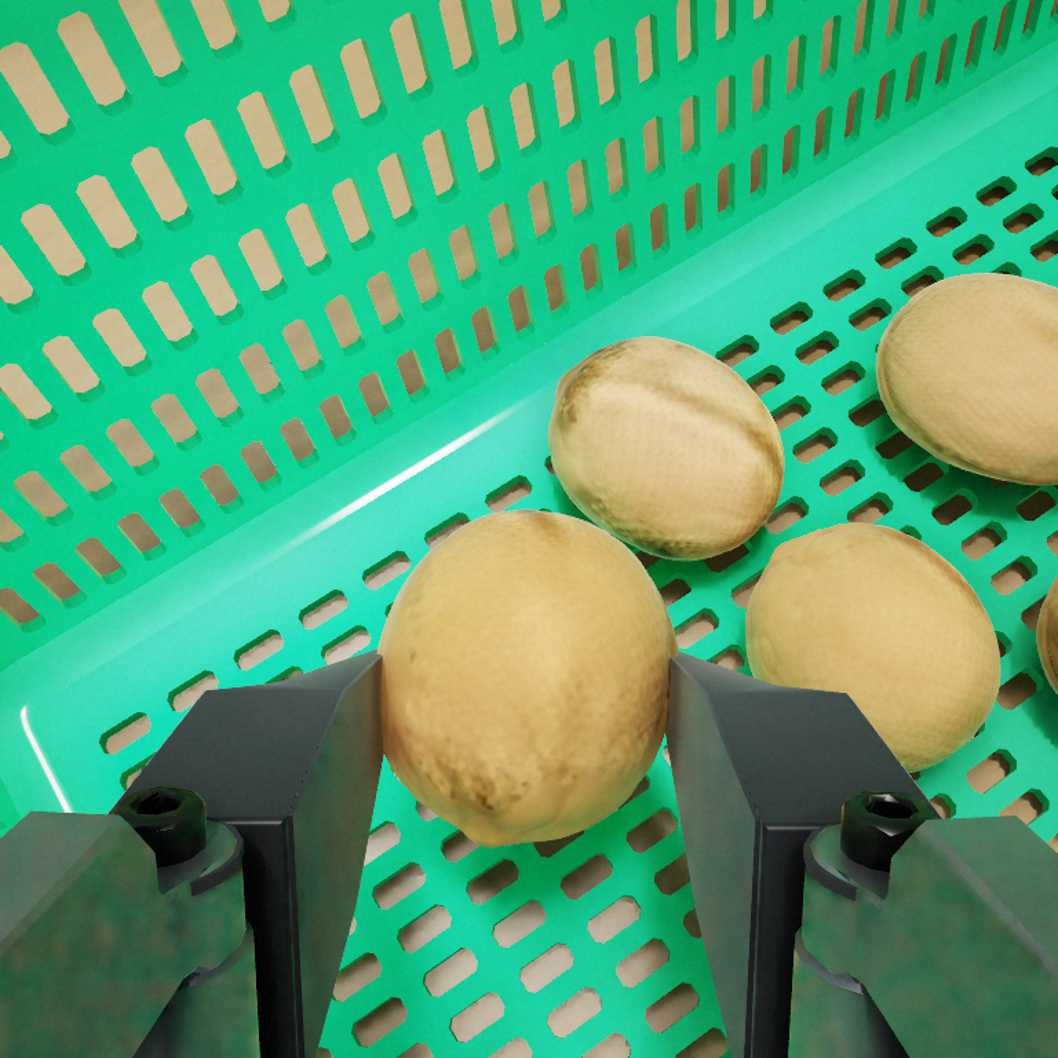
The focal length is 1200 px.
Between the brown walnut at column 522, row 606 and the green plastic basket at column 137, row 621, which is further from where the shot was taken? The green plastic basket
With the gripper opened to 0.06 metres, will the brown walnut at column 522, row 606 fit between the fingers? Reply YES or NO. YES
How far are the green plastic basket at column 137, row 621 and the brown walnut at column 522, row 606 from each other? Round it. 0.09 metres
